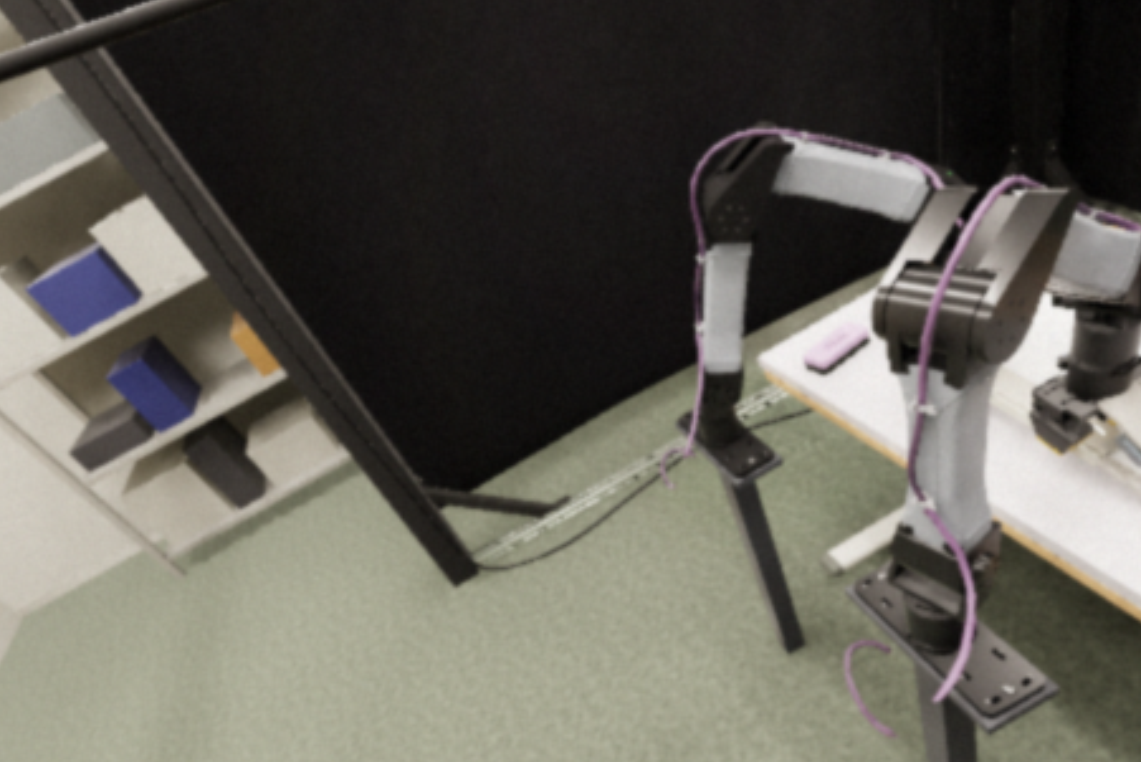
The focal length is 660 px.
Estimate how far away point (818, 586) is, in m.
1.519
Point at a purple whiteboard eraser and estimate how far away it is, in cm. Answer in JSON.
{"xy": [820, 360], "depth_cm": 109.6}
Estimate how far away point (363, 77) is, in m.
1.406
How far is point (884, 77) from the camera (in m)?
1.769
